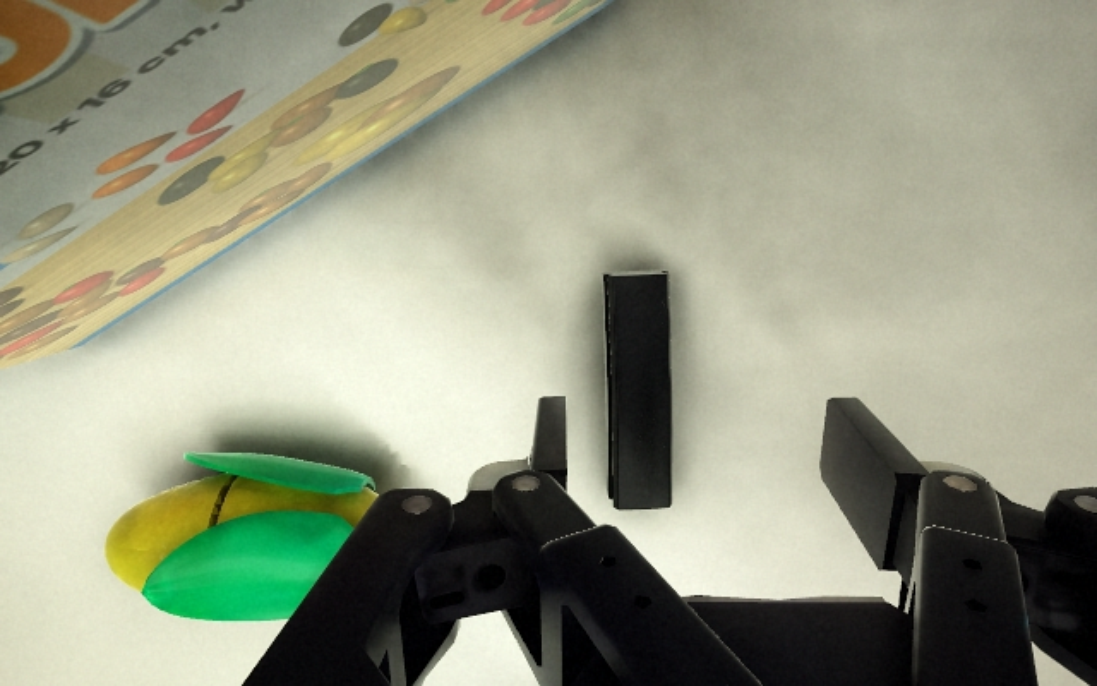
(1) From where this photo was taken, how far away is the small black block? No need to be exact.
Solution: 8 in
(2) How long is the small black block? No need to be exact.
Solution: 3 in
